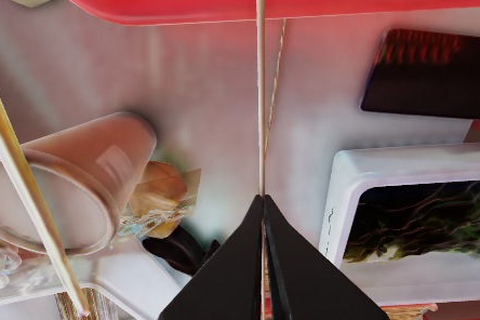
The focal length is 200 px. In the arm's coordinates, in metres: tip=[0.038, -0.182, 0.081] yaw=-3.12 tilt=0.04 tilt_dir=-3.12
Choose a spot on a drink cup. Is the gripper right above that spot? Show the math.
Drink cup: pixel (91, 175)
Going straight down, the gripper lands at: (253, 115)
Gap right in the picture ≈ -0.109 m
Gap up in the picture ≈ 0.007 m (measured in the arm's xy plane; from this camera angle, the point appears below the landing spot)
Picture right, in the arm's axes = (cos(yaw), sin(yaw)) = (cos(-3.12), sin(-3.12)) = (-1.000, -0.022)
Picture up, in the arm's axes = (-sin(yaw), cos(yaw)) = (0.022, -1.000)
Move = gap right × picture right + gap up × picture up = -0.109 × (-1.000, -0.022) + 0.007 × (0.022, -1.000) = (0.109, -0.005) m
Target = tip + move = (0.038, -0.182) + (0.109, -0.005) = (0.147, -0.187) m
Length of the move = √(0.109² + (-0.005)²) = 0.109 m
Lined up (within 0.02 m)? 0.109 ≥ 0.02, so no
